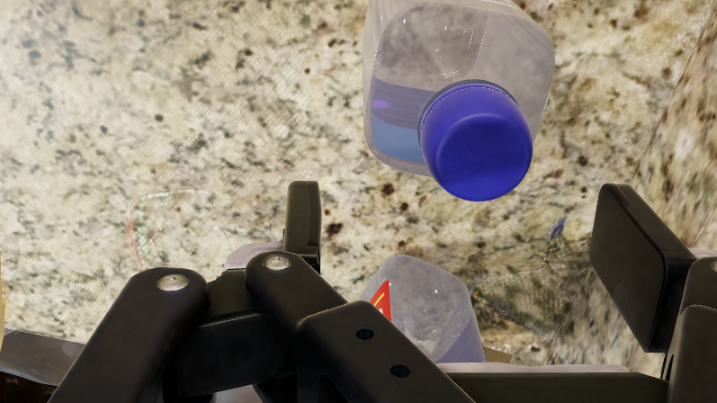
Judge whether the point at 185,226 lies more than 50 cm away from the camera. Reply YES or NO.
NO
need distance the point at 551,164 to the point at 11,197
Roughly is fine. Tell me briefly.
Straight-line distance, the point at 551,164 to the point at 11,197: 32 cm.
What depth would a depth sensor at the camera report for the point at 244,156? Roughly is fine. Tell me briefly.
From the lens, the point at 244,156 is about 38 cm away.
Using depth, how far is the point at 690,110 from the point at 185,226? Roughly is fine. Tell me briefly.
The distance of the point at 690,110 from the point at 185,226 is about 29 cm.
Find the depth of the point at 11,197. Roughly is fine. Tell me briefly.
In camera coordinates, the point at 11,197 has a depth of 39 cm.
